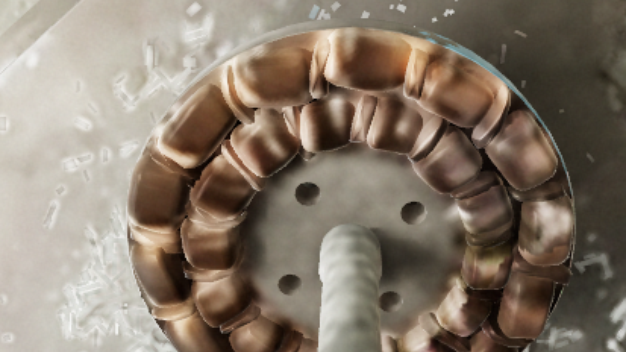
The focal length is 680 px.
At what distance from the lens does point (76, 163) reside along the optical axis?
0.871 ft

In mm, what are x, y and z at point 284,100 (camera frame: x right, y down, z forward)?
(-8, -20, 185)

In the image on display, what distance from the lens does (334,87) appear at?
190mm

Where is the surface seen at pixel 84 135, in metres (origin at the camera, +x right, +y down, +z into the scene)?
(-0.086, -0.015, 0.263)

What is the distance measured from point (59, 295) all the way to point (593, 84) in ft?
0.72

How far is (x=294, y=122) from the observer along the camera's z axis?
190 millimetres

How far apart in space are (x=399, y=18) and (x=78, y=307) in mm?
167

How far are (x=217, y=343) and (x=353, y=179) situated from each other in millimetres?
70

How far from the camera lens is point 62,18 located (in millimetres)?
256

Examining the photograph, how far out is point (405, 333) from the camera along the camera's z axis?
22.2 cm

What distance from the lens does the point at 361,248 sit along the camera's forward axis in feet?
0.64

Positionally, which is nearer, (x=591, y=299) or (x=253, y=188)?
(x=253, y=188)

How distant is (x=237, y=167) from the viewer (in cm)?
19.4

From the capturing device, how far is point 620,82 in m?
0.25

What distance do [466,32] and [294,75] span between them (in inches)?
3.70

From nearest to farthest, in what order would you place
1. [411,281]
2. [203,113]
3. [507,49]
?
1. [203,113]
2. [411,281]
3. [507,49]

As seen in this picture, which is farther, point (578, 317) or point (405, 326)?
point (578, 317)

